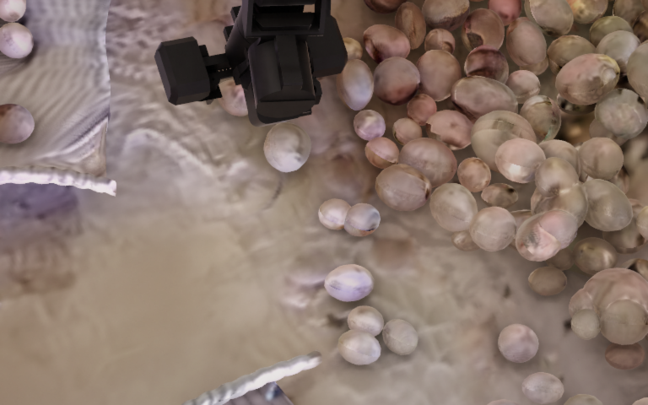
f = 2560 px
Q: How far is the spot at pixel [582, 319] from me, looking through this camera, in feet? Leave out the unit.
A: 8.3
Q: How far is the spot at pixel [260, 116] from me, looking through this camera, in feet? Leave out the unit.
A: 8.1
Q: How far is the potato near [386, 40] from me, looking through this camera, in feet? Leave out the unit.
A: 8.7
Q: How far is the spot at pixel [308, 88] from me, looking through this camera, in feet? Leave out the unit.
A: 7.9
